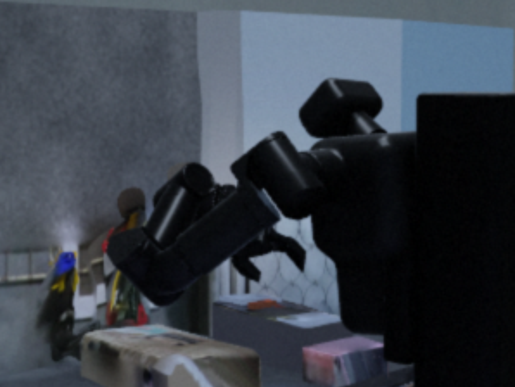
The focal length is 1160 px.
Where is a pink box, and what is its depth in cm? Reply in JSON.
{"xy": [317, 374], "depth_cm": 242.4}
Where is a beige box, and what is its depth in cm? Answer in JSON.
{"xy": [133, 360], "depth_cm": 229.4}
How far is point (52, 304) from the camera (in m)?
2.55
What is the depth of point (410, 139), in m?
2.03
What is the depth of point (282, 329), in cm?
254.3
